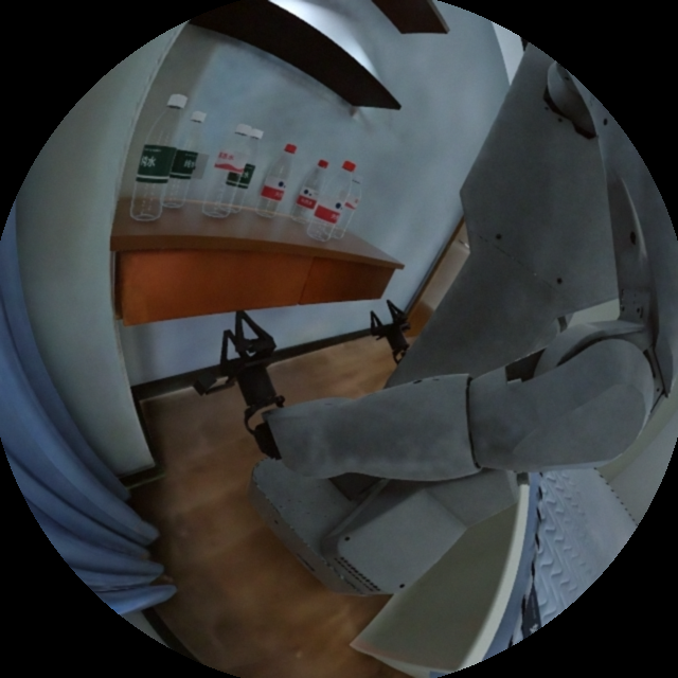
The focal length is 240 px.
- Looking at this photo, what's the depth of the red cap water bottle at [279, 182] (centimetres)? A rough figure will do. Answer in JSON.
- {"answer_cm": 55}
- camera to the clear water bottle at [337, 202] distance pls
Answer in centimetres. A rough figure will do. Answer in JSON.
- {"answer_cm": 53}
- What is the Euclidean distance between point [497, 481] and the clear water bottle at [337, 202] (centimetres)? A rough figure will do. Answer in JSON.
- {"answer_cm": 71}
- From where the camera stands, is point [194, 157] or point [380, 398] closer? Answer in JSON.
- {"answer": "point [380, 398]"}
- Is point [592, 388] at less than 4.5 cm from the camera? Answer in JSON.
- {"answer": false}
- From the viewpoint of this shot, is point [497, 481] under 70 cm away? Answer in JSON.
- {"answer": true}
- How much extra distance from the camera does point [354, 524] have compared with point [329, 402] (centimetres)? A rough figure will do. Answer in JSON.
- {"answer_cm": 11}
